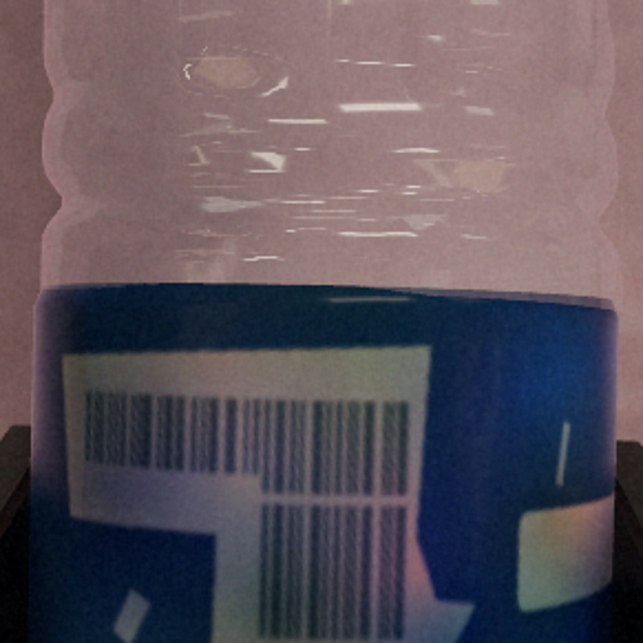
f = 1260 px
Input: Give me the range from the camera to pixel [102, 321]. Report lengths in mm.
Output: 116 mm.
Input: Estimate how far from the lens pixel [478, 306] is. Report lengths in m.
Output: 0.111 m.
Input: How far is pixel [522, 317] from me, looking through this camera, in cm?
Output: 11.4 cm.
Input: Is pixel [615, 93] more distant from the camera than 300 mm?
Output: No.
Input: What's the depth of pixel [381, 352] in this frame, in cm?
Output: 10.9 cm.
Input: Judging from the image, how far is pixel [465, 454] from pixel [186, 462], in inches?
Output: 1.0 in.
